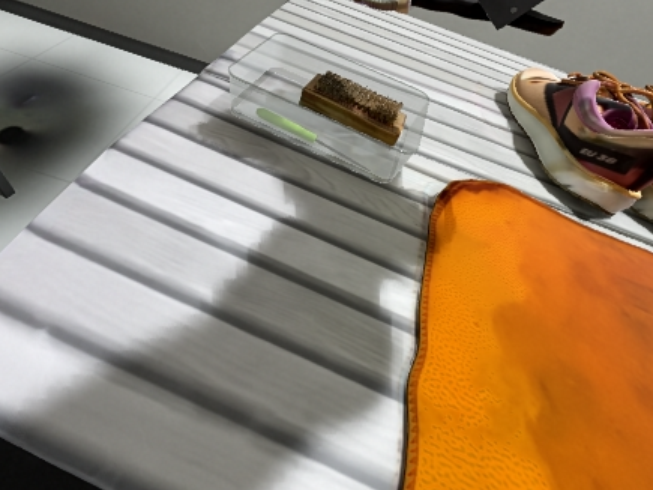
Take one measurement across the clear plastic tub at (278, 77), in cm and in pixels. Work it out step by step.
Physical size ≈ 18.4 cm
Edge pixels: (235, 60), (419, 145)
Apparent size = √((419 - 235)² + (145 - 60)²) = 203 px
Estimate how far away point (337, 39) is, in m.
0.474
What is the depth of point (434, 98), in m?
0.423
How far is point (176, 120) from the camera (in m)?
0.281
